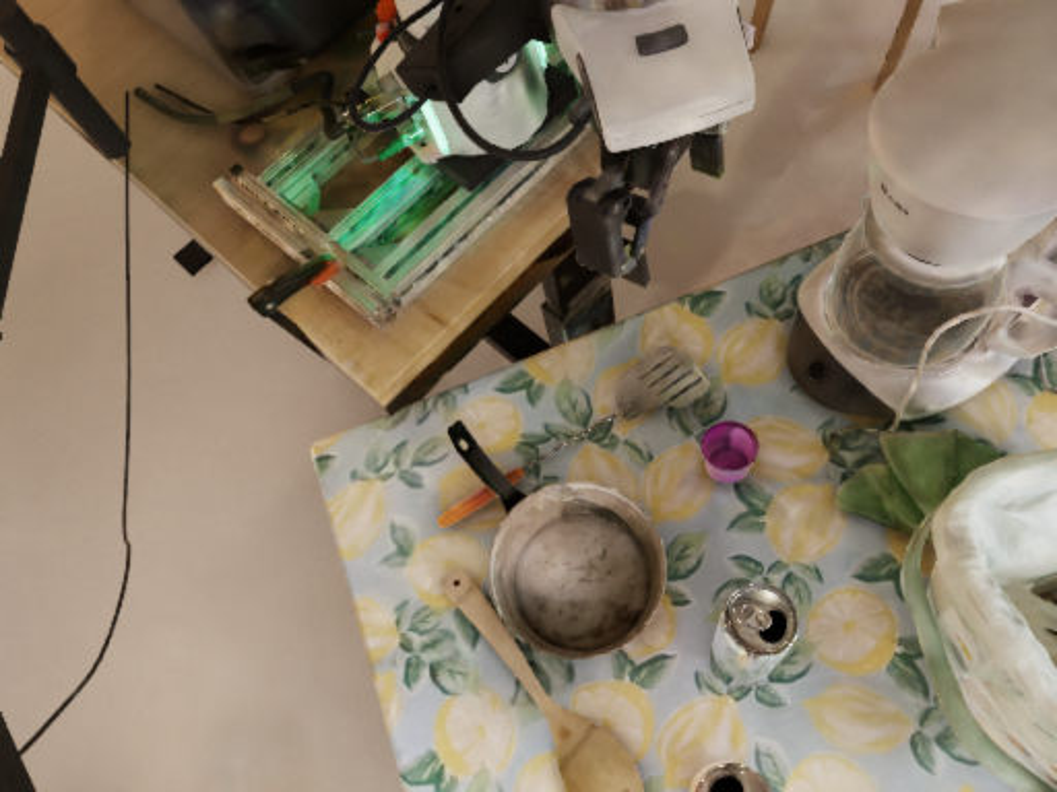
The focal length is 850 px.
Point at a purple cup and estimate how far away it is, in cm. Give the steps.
Location: (723, 456)
Edges: (730, 420), (730, 482)
Apparent span = 482 - 420 = 62 px
Physical span ≈ 5.8 cm
Distance from the camera = focal length * physical span / apparent span = 850 * 5.8 / 62 = 79.5 cm
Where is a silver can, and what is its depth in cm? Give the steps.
Location: (742, 650)
Edges: (718, 620), (792, 645)
Apparent span = sqrt((792 - 718)^2 + (645 - 620)^2) = 78 px
Physical span ≈ 5.5 cm
Distance from the camera = focal length * physical span / apparent span = 850 * 5.5 / 78 = 59.9 cm
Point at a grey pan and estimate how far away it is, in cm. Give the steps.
Location: (589, 595)
Edges: (489, 549), (642, 508)
Apparent span = sqrt((642 - 489)^2 + (549 - 508)^2) = 158 px
Physical span ≈ 14.5 cm
Distance from the camera = focal length * physical span / apparent span = 850 * 14.5 / 158 = 78.0 cm
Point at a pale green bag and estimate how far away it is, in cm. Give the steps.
Location: (1018, 512)
Edges: (994, 462), (994, 719)
Apparent span = 719 - 462 = 257 px
Physical span ≈ 17.4 cm
Distance from the camera = focal length * physical span / apparent span = 850 * 17.4 / 257 = 57.5 cm
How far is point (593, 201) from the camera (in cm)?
44.2
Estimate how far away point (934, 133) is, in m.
0.600
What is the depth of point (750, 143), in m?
1.931
